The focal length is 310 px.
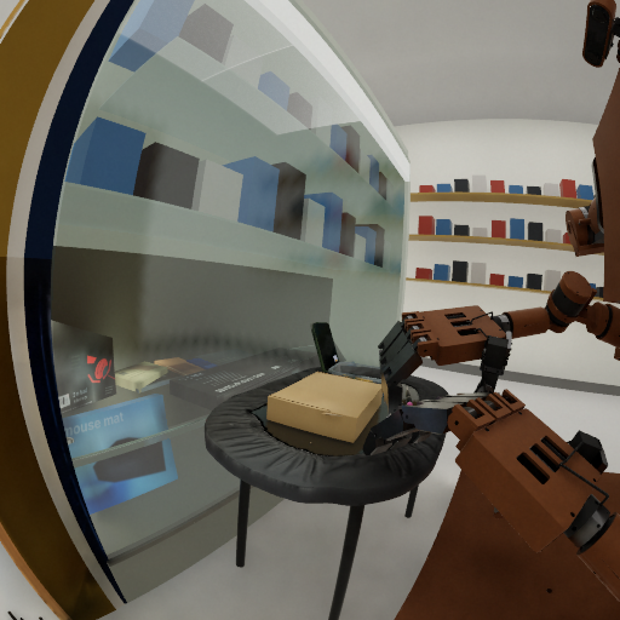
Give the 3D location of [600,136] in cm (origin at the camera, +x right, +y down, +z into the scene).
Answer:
(47.8, -28.6, 28.0)

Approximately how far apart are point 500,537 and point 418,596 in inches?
7.07

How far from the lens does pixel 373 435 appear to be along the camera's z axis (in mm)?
353

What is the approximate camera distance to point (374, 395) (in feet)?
1.788

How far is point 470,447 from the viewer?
0.221 metres

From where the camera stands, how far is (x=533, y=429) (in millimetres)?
236

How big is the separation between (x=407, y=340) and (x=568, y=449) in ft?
0.961

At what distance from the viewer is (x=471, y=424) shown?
0.231 metres

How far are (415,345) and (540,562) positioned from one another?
399 mm

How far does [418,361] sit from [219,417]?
1.104 feet

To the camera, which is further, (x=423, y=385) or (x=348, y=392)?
(x=423, y=385)

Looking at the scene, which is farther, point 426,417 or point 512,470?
point 426,417

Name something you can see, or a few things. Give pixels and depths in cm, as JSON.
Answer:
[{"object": "brown cardboard box", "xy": [308, 409], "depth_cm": 47.1}, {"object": "black phone", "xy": [327, 360], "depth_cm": 84.9}]

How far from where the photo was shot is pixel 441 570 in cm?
26.8

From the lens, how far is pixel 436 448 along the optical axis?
0.415 m

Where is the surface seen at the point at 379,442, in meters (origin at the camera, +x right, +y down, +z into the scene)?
(0.087, 0.166, 0.352)

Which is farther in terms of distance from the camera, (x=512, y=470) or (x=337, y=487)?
(x=337, y=487)

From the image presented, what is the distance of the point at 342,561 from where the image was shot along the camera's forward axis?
38.3 cm
